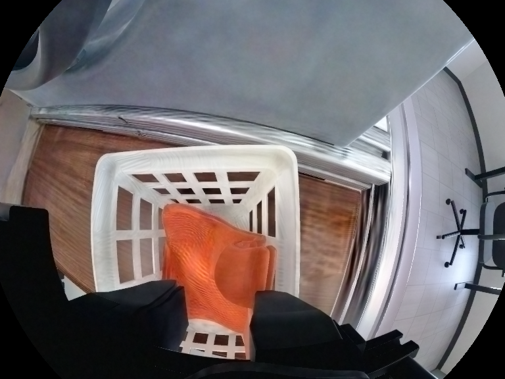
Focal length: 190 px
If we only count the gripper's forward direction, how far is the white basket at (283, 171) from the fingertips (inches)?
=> 0.4 inches
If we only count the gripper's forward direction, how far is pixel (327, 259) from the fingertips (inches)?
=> 2.6 inches
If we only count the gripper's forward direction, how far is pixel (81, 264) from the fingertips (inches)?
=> 2.4 inches
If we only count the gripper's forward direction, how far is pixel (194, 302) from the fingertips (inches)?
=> 2.1 inches
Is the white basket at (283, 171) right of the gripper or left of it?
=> Right
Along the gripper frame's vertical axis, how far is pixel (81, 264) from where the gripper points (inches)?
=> Down by 0.9 inches
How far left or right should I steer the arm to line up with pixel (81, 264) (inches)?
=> Left by 6.4 inches
